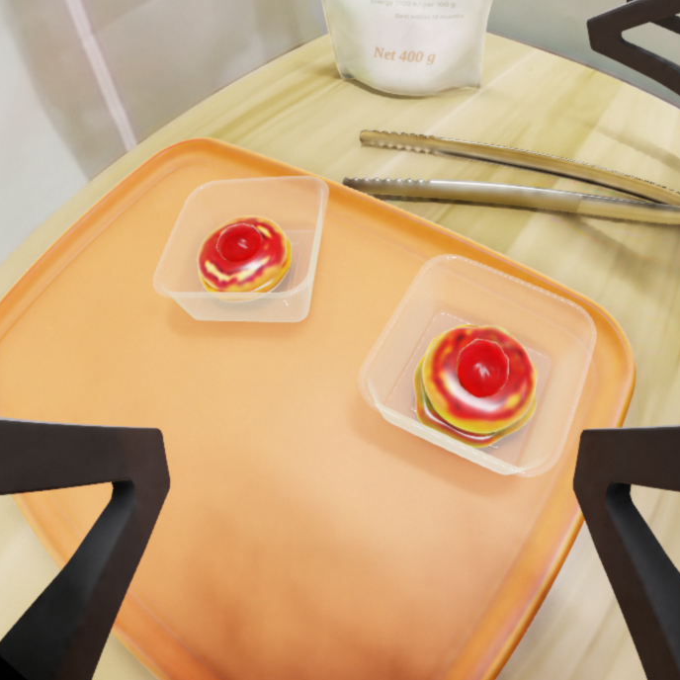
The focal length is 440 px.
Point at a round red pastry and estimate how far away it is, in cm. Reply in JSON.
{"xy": [492, 367], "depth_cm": 14.2}
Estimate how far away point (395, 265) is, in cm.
19.9
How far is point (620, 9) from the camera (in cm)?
12.3
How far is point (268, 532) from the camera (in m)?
0.138
